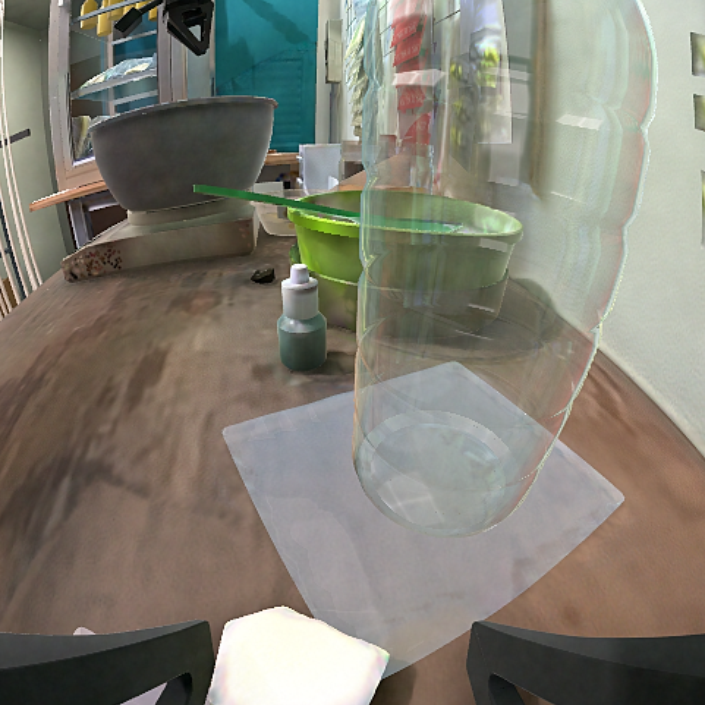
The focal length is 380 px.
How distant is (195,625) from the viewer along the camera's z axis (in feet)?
0.192

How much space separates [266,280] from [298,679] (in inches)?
10.43

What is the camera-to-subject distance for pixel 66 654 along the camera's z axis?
2.5 centimetres

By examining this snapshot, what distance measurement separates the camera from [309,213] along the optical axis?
10.64 inches

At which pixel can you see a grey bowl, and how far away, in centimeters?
(227,142), 27.8 centimeters

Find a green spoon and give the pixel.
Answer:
(334, 213)

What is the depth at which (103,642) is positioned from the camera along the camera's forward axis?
3.4 cm

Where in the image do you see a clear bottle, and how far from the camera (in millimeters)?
[500, 54], 41 millimeters

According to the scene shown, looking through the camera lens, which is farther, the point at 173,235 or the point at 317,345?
the point at 173,235

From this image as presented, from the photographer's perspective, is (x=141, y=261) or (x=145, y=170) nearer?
(x=145, y=170)

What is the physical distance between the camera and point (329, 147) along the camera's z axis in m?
0.547

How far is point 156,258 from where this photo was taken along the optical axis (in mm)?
327

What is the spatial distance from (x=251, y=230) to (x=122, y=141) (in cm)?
15.0

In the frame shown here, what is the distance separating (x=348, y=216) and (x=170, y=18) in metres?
0.482

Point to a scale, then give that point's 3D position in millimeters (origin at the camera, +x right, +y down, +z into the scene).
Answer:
(204, 236), at (-139, -112, 327)

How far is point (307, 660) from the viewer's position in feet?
0.207

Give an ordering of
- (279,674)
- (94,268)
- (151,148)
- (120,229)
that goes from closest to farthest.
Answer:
(279,674), (151,148), (94,268), (120,229)

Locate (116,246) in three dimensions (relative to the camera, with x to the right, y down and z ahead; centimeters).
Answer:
(-23.0, -11.0, 31.1)

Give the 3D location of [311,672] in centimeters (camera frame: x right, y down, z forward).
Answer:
(-0.9, 6.9, 6.0)

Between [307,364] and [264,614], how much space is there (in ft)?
0.396

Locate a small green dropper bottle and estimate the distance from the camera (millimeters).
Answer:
(308,349), 177 millimeters

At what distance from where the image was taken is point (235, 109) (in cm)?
26.5
